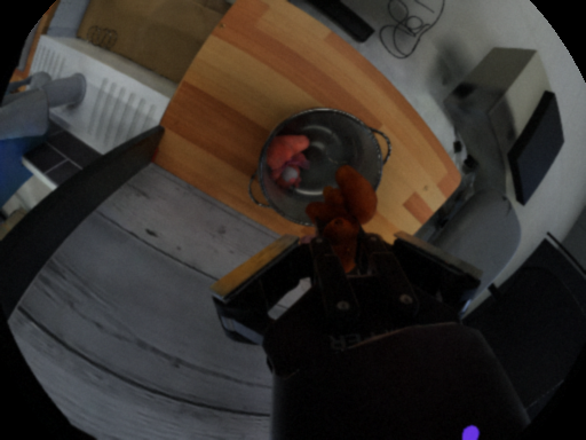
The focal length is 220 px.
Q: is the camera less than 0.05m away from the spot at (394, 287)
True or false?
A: False.
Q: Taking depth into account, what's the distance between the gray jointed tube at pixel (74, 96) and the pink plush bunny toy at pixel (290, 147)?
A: Approx. 0.302m.
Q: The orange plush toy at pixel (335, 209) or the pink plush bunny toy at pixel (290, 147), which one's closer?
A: The orange plush toy.
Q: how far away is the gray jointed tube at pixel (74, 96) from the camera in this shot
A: Approx. 0.157m.
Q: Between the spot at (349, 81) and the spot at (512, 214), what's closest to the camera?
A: The spot at (349, 81).
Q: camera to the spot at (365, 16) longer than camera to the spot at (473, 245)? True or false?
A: True.
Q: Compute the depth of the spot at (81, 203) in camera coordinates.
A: Approx. 0.116m.
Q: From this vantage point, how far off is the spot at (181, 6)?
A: Approx. 0.194m.
